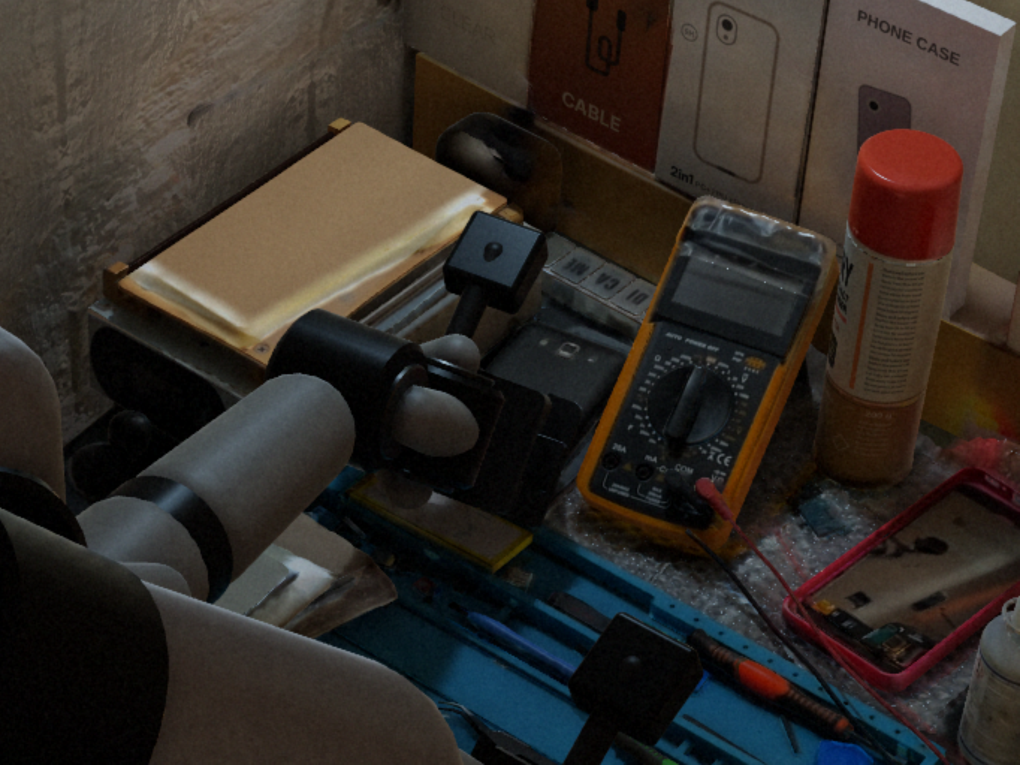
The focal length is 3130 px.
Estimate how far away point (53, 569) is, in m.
0.83
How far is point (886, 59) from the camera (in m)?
1.64
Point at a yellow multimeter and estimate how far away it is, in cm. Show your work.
Pixel: (738, 267)
Endpoints: (649, 532), (780, 218)
Apparent span = √((780 - 649)² + (532 - 218)²) = 340 px
Real span ≈ 18.6 cm
Depth = focal length · real span / apparent span = 3130 · 18.6 / 340 = 171.2 cm
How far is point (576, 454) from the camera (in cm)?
170.2
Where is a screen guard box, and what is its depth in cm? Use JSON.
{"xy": [458, 0], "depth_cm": 183.1}
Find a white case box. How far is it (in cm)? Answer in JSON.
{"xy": [760, 9], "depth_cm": 167.5}
